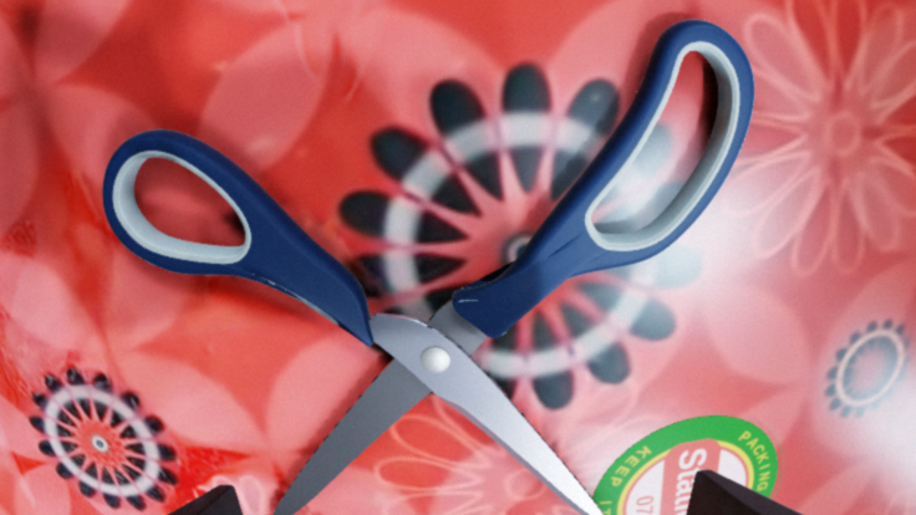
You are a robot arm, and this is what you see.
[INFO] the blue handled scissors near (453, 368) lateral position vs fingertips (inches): left 0.1
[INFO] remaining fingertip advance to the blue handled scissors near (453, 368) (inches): 2.6
